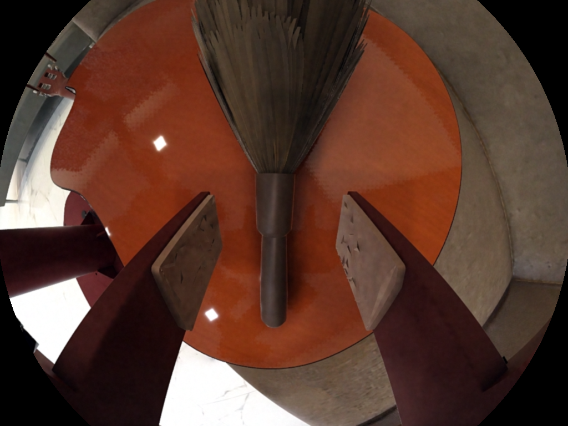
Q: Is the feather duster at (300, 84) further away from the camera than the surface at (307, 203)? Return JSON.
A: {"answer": false}
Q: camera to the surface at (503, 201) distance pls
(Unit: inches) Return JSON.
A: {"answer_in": 9.1}
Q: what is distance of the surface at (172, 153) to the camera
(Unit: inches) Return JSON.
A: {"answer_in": 4.4}
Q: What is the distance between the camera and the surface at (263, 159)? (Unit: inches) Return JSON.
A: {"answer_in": 3.1}
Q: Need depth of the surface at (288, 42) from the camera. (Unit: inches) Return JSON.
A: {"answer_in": 2.0}
